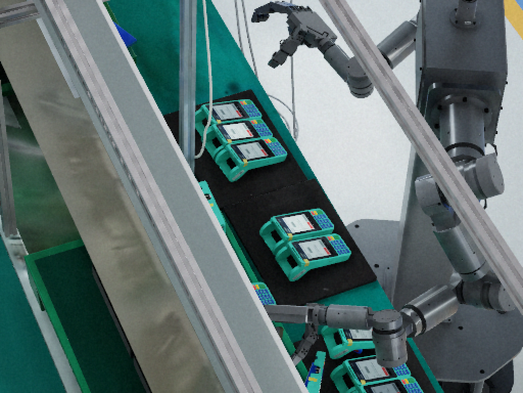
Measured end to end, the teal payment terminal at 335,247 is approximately 0.17 m.
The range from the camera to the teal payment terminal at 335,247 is 4.15 m.
